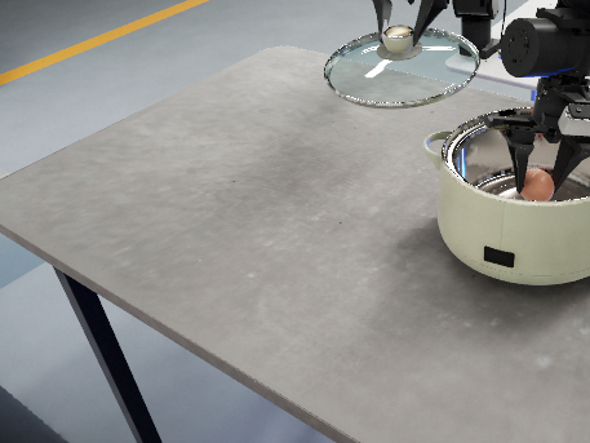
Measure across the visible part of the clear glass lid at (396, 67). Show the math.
Actual size ≈ 23.3 cm
Opposite edges: (324, 67), (478, 67)
Size in pixels = 478 - 324 = 154 px
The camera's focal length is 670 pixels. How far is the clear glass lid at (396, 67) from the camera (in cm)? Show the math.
Distance from the camera = focal length * actual size / size in pixels = 670 * 23.3 / 154 = 101.4 cm
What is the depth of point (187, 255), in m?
0.943
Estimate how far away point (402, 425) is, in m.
0.686
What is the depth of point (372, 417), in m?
0.697
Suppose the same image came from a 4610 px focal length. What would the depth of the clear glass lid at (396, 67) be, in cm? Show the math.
Distance from the camera = focal length * actual size / size in pixels = 4610 * 23.3 / 154 = 697.5 cm
